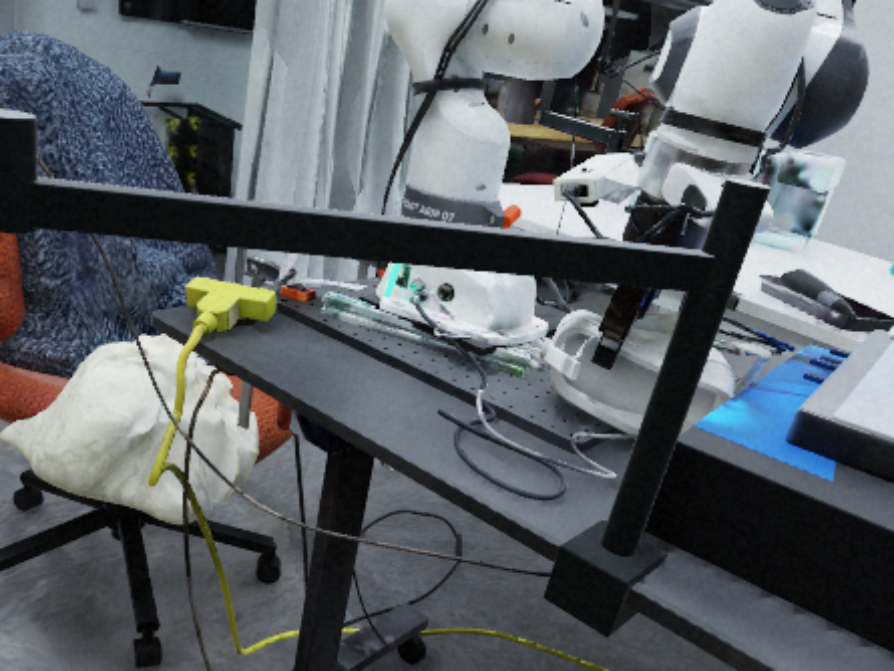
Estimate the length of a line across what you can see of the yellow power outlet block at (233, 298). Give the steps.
Physical size: about 8.9 cm
Edges: (197, 308), (266, 290)
Size in pixels = sqrt((266 - 197)^2 + (308 - 290)^2) = 71 px
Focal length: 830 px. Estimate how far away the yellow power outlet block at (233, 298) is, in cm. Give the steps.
Distance from the camera = focal length * physical size / size in pixels = 830 * 8.9 / 71 = 104.0 cm
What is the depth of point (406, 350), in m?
0.980
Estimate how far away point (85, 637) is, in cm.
157.1
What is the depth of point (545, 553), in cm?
67.6
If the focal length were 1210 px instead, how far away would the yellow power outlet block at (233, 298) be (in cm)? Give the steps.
Distance from the camera = focal length * physical size / size in pixels = 1210 * 8.9 / 71 = 151.7 cm
